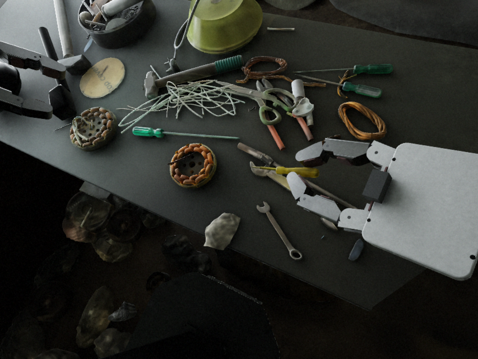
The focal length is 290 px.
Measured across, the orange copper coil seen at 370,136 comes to 69 mm.
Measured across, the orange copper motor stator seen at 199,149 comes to 112 mm.
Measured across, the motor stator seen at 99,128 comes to 134 mm.
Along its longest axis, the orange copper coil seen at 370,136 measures 116 mm.
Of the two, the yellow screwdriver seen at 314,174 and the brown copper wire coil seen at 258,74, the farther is the brown copper wire coil.
